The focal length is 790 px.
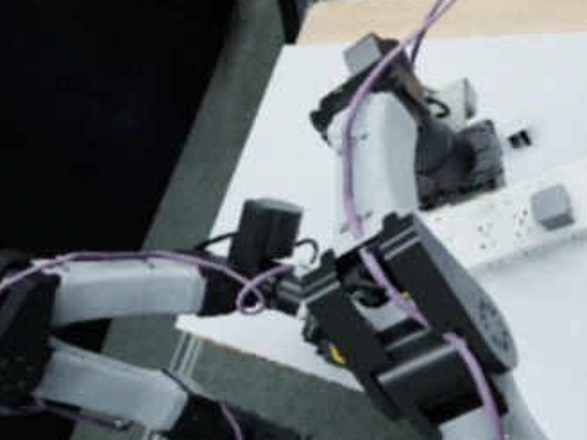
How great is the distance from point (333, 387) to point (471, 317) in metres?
1.323

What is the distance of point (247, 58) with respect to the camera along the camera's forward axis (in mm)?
2444

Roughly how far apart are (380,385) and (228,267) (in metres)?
0.405

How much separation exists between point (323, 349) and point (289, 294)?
0.079m

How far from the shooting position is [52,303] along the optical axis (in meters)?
0.755

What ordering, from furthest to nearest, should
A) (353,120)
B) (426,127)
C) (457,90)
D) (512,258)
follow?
(512,258) > (457,90) > (426,127) > (353,120)

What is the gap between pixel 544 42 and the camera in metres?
1.002

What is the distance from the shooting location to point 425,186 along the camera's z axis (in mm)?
825

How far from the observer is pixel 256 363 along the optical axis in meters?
1.943

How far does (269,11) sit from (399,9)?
1.304 m

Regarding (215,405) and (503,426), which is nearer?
(503,426)

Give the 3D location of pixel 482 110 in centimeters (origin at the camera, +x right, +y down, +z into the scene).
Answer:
(24.5, -14.2, 102.4)

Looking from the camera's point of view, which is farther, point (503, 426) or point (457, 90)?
point (457, 90)

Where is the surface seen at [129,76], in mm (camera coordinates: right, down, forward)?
(-463, -408, 2297)

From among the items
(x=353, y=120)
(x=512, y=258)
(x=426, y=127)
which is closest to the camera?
(x=353, y=120)

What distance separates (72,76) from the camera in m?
2.180

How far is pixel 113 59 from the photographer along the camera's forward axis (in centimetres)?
225.3

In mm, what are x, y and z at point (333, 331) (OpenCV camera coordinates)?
(27, 73, 516)

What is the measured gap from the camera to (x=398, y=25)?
1211mm

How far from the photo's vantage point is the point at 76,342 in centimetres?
226.9

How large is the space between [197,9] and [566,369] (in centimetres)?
190.4

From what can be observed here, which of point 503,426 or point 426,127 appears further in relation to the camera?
point 426,127

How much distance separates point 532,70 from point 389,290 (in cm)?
59.8
